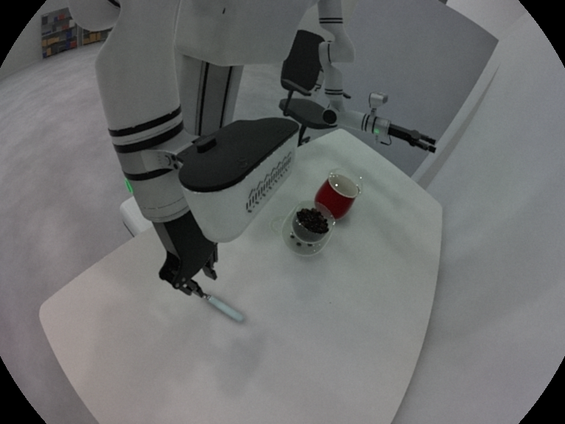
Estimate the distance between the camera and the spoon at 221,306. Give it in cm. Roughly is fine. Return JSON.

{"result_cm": 31}

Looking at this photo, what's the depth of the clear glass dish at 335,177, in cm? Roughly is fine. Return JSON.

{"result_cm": 46}

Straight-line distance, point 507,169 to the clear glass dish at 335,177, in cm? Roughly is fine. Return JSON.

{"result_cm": 60}

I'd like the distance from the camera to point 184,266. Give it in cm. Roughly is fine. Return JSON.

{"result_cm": 21}

